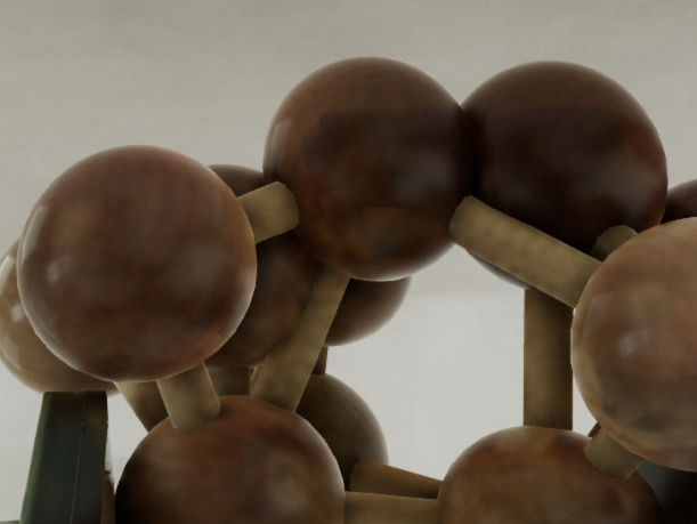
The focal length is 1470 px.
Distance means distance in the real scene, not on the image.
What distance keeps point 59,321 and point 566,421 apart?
0.054m

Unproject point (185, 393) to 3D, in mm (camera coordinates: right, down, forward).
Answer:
(-16, 13, 146)

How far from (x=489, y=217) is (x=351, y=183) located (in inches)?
0.58

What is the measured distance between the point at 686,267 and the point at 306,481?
0.042m

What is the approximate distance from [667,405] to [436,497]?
3.8 cm

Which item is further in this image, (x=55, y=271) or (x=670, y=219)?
(x=670, y=219)

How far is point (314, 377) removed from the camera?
17.8cm

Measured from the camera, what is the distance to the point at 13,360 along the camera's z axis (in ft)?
0.557

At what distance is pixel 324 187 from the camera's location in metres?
0.147

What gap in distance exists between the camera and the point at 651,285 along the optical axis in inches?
5.28

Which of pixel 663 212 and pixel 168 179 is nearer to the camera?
pixel 168 179

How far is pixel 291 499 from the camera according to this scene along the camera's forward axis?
145 mm

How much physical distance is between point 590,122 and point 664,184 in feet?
0.038

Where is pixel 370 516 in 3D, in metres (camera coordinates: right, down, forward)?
(0.002, 0.026, 0.153)

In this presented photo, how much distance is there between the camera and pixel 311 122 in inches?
5.85

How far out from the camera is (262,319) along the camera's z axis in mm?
150

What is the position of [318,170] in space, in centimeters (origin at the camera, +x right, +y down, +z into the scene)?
(-0.3, -0.9, 14.7)

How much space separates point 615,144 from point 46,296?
0.192 feet

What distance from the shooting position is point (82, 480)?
14.0 cm

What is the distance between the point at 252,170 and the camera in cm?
15.8
